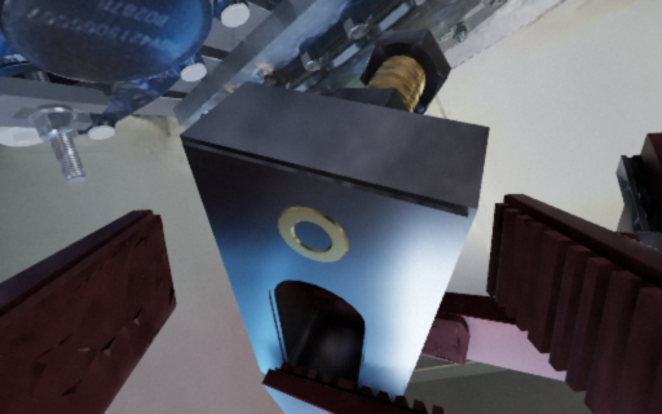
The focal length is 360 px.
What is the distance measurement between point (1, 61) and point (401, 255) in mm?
315

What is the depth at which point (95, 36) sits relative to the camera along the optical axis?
231 millimetres

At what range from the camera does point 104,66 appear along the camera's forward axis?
0.854 ft

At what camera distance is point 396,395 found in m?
0.08

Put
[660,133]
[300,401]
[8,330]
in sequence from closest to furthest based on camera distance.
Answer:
1. [8,330]
2. [300,401]
3. [660,133]

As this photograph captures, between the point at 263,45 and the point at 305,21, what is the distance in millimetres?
61

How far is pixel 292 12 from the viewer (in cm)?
41.9

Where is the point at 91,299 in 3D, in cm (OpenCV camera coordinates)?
(-3.3, 1.3, 4.9)

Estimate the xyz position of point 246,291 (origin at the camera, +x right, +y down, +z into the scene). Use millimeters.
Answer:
(-17, 17, 74)

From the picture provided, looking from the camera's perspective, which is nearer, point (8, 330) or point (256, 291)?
point (8, 330)

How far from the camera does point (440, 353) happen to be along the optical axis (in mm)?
101

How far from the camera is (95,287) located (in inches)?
1.96

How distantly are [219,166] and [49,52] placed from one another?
0.26 m

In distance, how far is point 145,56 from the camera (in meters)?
0.27

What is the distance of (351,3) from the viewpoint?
42.2 cm

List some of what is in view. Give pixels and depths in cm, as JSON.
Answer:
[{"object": "metal clamp", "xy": [298, 205], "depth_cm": 4.9}]

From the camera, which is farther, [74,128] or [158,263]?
[74,128]

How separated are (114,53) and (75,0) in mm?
53
